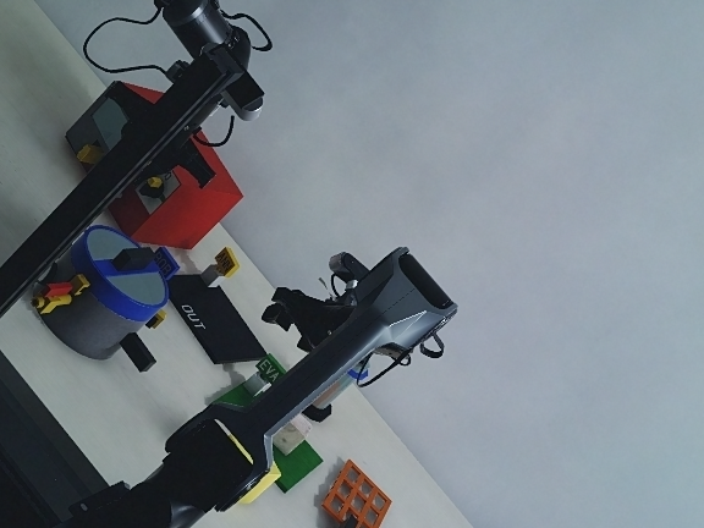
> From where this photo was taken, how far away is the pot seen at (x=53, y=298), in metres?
2.12
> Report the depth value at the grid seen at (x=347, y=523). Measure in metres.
2.32
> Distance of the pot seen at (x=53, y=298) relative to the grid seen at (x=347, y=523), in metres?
0.50
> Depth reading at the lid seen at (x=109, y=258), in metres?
2.18
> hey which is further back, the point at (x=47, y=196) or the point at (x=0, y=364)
point at (x=47, y=196)
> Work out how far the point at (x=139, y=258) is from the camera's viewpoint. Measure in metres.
2.18
